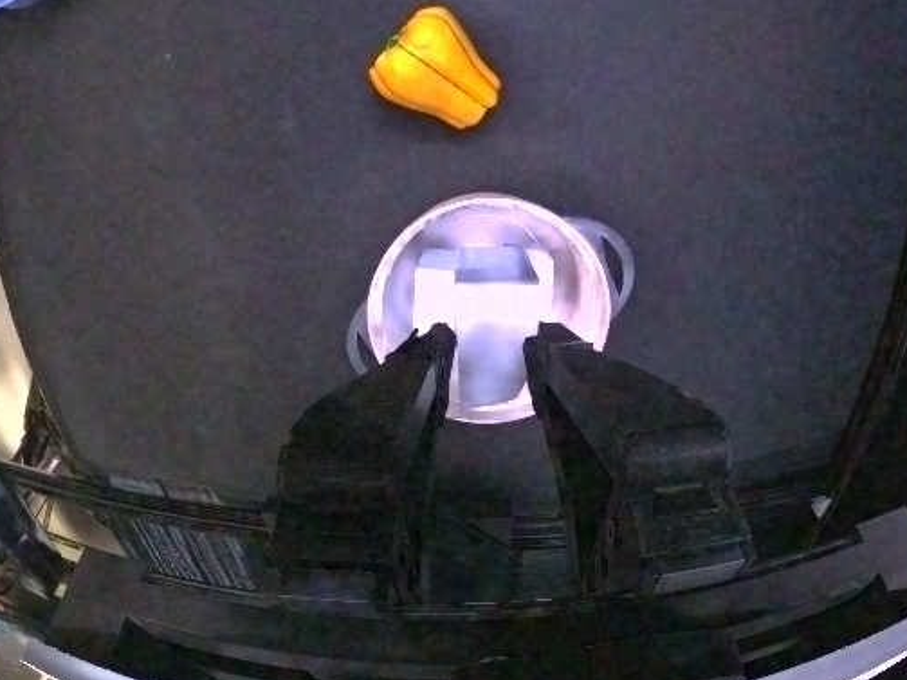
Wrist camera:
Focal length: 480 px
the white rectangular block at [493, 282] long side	4.7 centimeters
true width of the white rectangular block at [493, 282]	2.2 centimeters
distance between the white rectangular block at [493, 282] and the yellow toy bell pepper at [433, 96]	12.4 centimeters
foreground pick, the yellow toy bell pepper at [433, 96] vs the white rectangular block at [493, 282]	The white rectangular block
